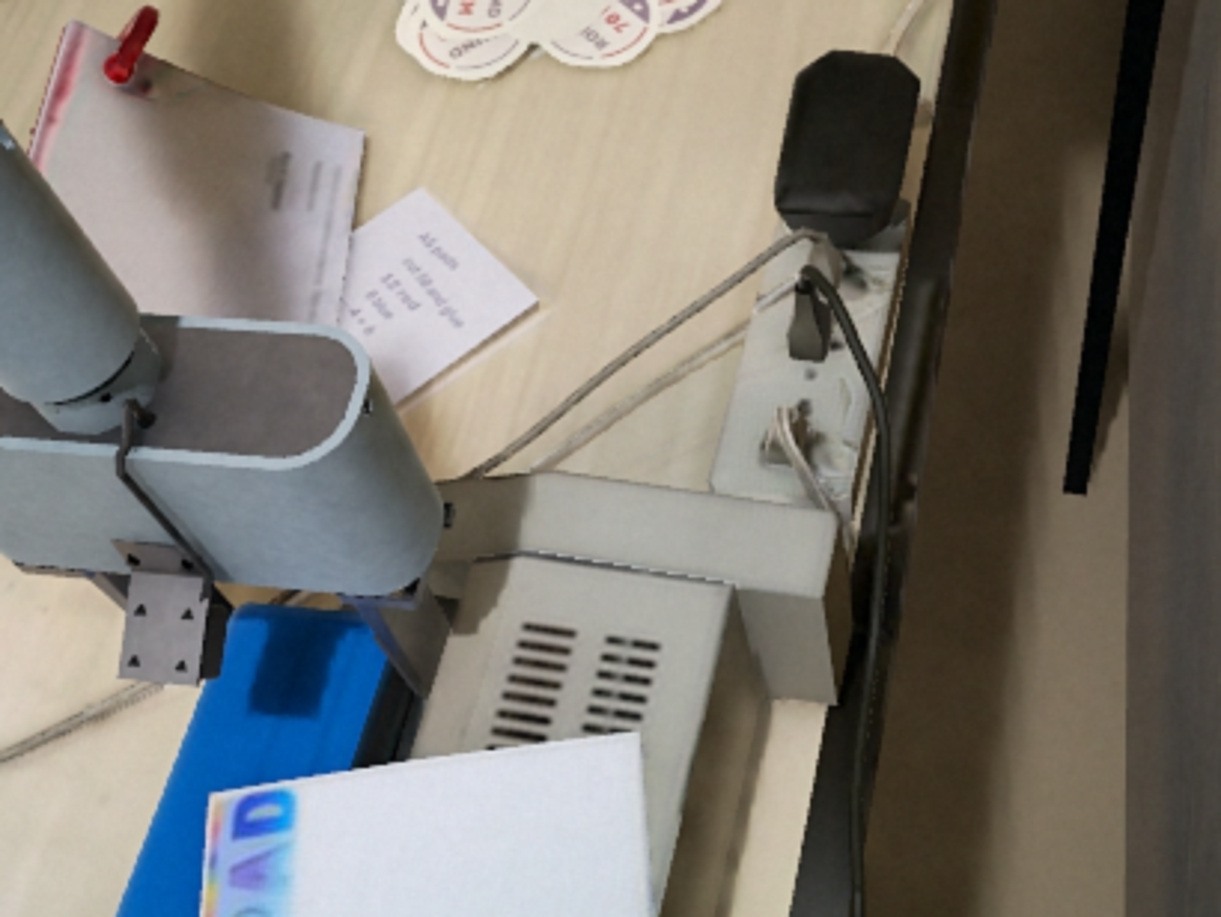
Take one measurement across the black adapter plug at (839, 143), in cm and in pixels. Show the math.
Physical size ≈ 5.8 cm
Edge pixels: (783, 133), (908, 156)
Size in the image = √((908 - 783)² + (156 - 133)²) = 127 px
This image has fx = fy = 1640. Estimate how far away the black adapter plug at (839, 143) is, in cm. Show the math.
Depth = focal length × physical size / size in the image = 1640 × 5.8 / 127 = 74.9 cm
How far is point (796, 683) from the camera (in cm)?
65.0
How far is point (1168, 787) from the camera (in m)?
1.068
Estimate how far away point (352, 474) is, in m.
0.459
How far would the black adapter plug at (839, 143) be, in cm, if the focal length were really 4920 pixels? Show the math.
Depth = focal length × physical size / size in the image = 4920 × 5.8 / 127 = 224.7 cm
